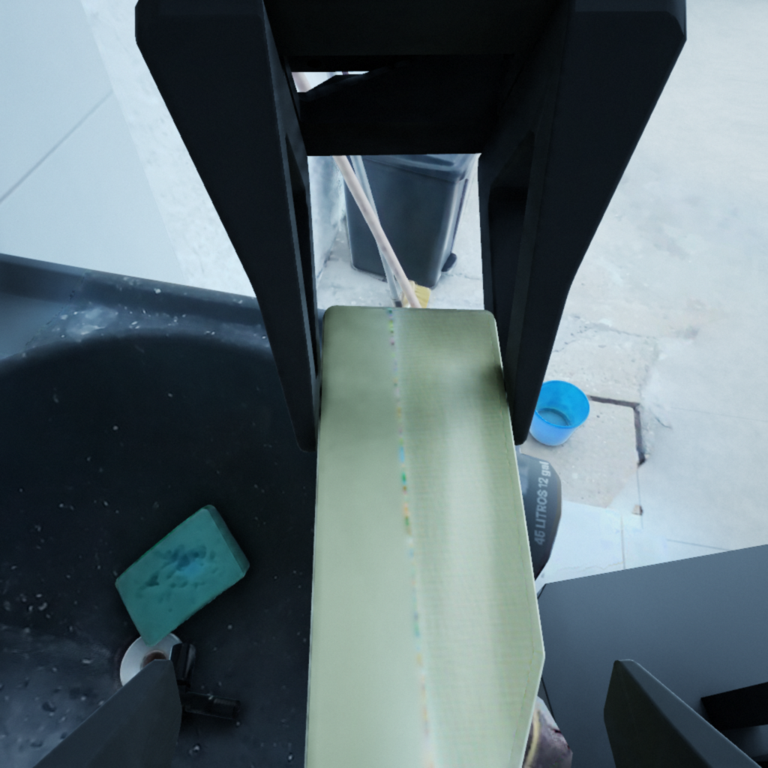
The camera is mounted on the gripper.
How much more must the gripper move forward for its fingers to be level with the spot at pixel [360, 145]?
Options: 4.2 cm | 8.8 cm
8.8 cm
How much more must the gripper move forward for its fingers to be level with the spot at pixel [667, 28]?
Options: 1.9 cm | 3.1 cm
3.1 cm
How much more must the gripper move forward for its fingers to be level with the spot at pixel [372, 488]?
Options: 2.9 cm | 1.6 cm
1.6 cm
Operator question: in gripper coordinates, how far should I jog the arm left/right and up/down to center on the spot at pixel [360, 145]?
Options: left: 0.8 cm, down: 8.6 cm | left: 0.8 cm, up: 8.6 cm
left: 0.8 cm, up: 8.6 cm
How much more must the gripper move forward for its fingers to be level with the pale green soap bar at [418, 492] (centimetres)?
1.5 cm
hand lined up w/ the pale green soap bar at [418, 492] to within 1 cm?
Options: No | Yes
No
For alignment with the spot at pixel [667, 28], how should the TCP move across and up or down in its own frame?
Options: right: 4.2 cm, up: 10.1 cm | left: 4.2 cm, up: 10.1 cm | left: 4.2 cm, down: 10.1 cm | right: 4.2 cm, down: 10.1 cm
right: 4.2 cm, up: 10.1 cm
